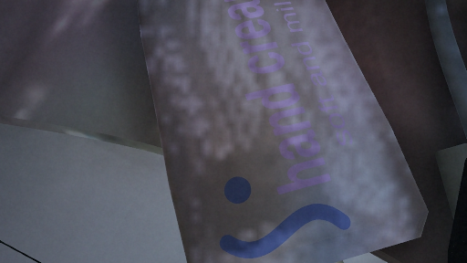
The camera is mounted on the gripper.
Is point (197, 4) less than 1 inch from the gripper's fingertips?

No

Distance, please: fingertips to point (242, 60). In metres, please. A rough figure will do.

0.06 metres

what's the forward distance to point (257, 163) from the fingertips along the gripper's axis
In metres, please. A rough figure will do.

0.03 metres

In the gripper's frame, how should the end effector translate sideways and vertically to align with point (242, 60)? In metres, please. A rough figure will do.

Right: 0.01 metres and up: 0.02 metres

